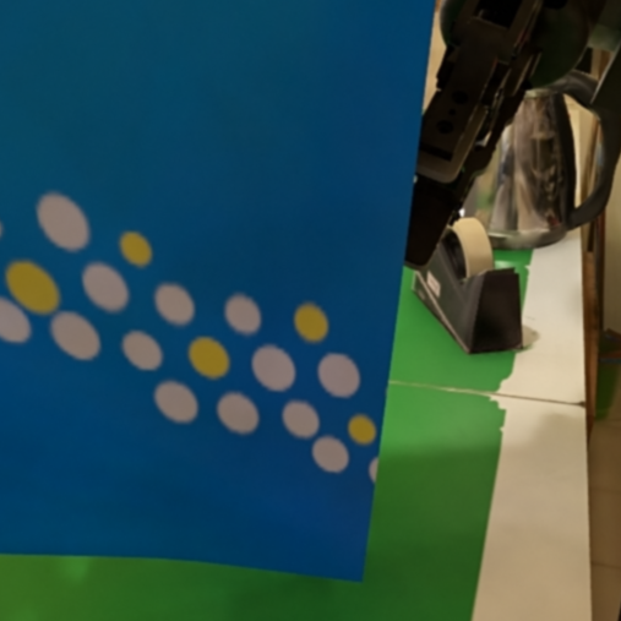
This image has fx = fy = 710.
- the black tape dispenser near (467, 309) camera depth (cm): 64.0
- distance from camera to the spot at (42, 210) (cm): 23.8
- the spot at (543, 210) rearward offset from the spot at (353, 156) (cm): 64.1
